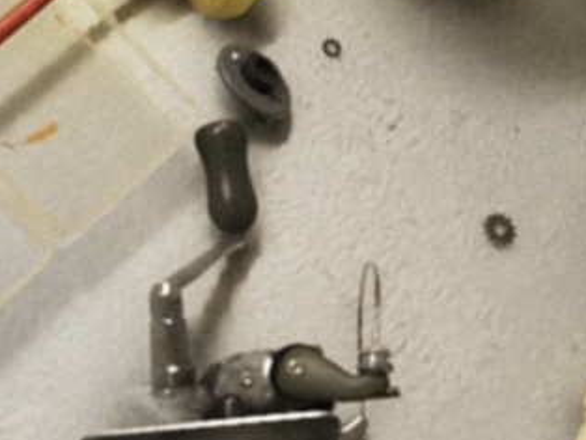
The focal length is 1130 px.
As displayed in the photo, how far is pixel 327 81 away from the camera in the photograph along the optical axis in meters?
0.41

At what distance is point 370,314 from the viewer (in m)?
0.38

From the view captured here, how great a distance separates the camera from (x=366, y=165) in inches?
15.77

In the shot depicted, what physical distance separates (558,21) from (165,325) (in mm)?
223

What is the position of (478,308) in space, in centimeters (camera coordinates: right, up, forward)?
(6.4, -3.1, 39.7)

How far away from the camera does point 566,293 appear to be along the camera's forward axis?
0.41m

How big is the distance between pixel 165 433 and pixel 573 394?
197 mm

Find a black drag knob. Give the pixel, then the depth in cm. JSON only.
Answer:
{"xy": [262, 84], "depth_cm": 37.8}

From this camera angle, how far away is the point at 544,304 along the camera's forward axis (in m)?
0.41

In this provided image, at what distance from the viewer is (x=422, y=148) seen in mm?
412

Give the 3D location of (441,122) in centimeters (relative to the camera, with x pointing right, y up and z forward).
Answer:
(5.3, 3.5, 41.9)

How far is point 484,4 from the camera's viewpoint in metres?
0.45

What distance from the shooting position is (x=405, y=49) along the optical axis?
0.42 m
